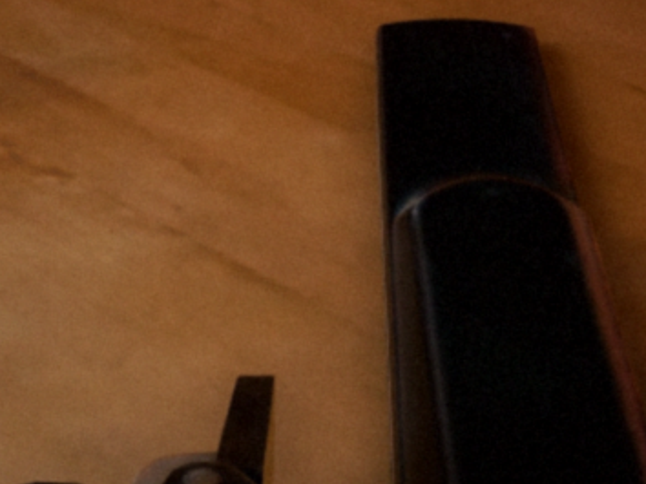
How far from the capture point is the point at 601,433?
0.504 feet

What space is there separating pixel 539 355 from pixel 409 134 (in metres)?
0.086

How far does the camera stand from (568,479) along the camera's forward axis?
0.480ft

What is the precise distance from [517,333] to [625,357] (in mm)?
22

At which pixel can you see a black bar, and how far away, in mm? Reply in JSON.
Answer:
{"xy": [462, 256], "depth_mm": 188}

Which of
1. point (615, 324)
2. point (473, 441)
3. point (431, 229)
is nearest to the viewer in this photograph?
point (473, 441)

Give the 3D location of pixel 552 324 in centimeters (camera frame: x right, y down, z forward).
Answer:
(4.8, 1.7, 17.3)

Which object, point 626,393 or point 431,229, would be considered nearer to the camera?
point 626,393

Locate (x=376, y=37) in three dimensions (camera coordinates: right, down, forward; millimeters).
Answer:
(17, -65, 272)

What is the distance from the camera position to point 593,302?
17.9 centimetres

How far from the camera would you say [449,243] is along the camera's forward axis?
191mm

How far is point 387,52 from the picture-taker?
0.260 m

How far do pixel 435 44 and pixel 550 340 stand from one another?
0.122 metres

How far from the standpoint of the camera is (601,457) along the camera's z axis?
0.150 m

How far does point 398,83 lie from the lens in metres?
0.249

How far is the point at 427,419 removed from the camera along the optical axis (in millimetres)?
161

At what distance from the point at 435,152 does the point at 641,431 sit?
0.098 metres

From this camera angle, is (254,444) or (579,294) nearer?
(254,444)
